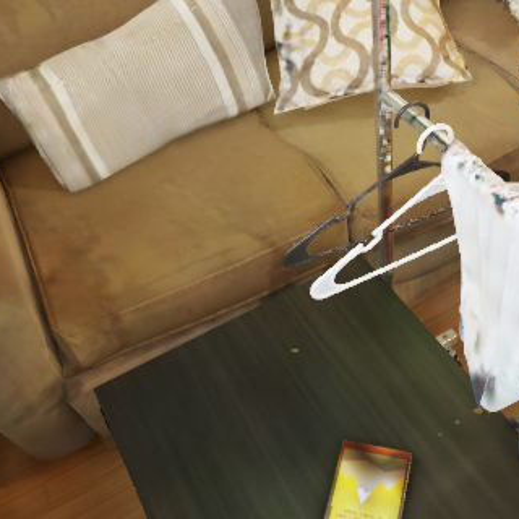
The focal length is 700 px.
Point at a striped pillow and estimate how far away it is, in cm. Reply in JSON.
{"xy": [135, 107], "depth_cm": 157.6}
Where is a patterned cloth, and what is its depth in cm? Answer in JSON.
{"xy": [514, 274], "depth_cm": 87.4}
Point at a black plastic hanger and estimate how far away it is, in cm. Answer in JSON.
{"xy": [299, 255], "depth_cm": 106.0}
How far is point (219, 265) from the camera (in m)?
1.371
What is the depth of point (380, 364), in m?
1.188
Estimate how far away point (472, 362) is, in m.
1.053
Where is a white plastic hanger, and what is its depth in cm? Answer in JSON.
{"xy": [323, 287], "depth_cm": 103.9}
